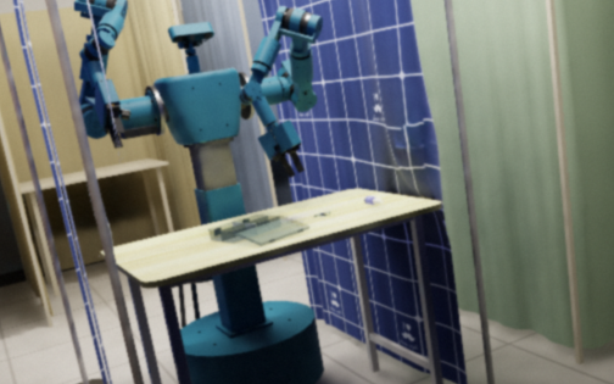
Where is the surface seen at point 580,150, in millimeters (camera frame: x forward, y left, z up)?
(2515, -979, 149)

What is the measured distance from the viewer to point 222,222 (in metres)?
2.57

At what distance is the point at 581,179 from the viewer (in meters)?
2.53

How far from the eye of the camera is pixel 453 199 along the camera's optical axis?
315.2 cm

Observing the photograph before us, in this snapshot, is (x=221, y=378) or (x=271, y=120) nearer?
(x=271, y=120)

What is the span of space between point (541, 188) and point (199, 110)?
4.233 feet

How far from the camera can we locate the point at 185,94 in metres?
2.53

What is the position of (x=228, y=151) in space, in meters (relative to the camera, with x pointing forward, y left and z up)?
(2.647, 0.285, 0.146)

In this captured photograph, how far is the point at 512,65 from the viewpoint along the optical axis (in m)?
2.65

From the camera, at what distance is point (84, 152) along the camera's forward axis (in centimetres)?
180.6

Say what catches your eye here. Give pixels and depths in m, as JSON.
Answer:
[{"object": "transparent grey case", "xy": [268, 226], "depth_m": 2.261}]

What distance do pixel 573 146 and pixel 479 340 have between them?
948 millimetres

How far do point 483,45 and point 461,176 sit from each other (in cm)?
58.8

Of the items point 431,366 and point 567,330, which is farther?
point 567,330

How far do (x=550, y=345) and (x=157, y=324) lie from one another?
2112mm

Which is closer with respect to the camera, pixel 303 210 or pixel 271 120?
pixel 271 120

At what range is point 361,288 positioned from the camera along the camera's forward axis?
109.87 inches

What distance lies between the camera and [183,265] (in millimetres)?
2040
